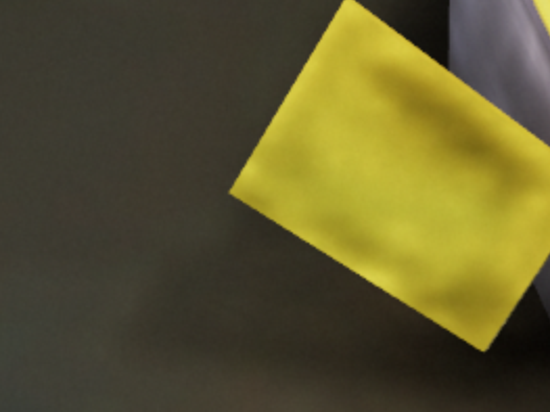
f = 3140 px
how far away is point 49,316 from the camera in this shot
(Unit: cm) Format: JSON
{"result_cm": 40.2}
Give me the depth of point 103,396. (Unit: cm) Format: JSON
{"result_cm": 39.6}
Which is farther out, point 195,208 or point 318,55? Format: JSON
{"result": "point 195,208"}
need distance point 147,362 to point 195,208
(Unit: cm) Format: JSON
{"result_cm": 2.3}
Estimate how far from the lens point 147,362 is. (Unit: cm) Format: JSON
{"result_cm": 39.9}
